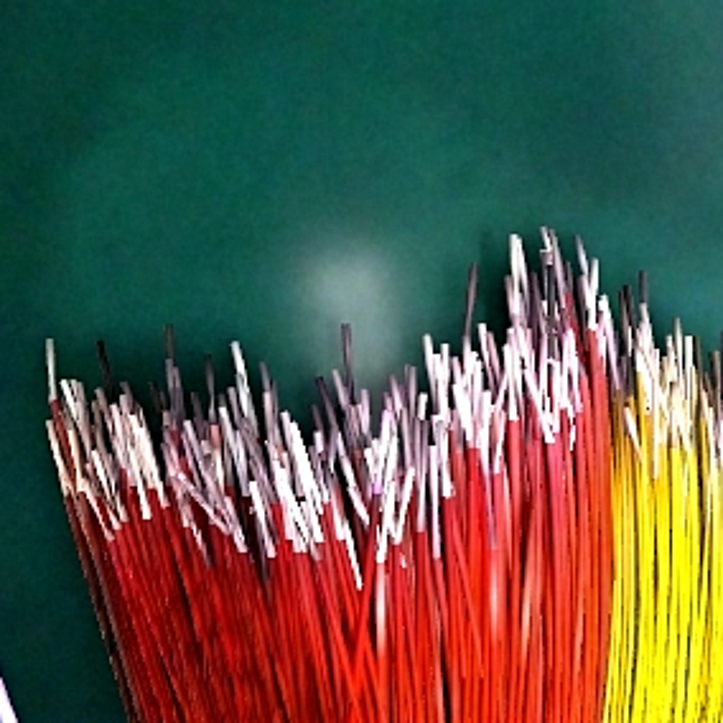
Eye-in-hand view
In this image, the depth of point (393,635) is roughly 4.1 inches.
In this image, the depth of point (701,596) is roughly 4.2 inches.
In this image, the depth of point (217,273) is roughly 4.5 inches.
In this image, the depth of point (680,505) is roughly 4.2 inches.
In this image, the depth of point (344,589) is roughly 4.0 inches.
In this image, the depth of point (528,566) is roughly 4.1 inches.
